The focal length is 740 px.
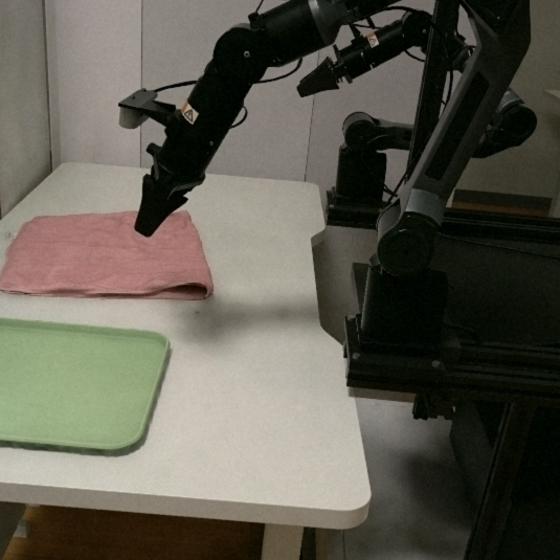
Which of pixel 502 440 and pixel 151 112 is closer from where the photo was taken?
pixel 151 112

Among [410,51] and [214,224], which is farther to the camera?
[410,51]

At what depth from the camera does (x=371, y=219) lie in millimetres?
1444

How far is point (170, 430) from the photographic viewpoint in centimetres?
79.7

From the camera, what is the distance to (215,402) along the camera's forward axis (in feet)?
2.818

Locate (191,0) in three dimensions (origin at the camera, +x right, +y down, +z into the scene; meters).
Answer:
(-0.197, -0.613, 1.653)

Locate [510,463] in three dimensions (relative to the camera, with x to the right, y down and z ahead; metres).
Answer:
(0.321, 0.256, 1.025)

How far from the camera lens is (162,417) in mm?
820

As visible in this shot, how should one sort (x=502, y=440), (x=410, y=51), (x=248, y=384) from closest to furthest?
(x=248, y=384) → (x=502, y=440) → (x=410, y=51)

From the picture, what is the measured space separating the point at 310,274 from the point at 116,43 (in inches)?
31.46

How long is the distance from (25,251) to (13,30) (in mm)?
509

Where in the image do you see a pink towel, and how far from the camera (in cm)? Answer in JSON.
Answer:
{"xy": [37, 259], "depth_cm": 117.8}

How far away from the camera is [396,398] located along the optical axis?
7.016 feet

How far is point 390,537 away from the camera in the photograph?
4.102 ft

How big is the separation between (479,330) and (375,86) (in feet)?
2.876

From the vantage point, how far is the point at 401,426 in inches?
61.95

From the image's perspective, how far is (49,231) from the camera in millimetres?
1298

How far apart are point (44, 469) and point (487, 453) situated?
827 millimetres
